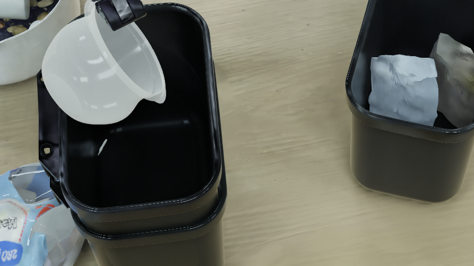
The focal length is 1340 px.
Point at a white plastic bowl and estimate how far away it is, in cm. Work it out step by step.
Pixel: (76, 74)
Opposite edges: (75, 20), (124, 118)
Size in pixels = sqrt((124 - 75)**2 + (118 - 20)**2) = 110 px
Real size ~ 8.4 cm
Depth = focal length * real size / size in pixels = 1340 * 8.4 / 110 = 102.3 cm
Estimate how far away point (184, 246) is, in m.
1.11
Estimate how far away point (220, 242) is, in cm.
115.3
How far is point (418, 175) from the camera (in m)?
1.21
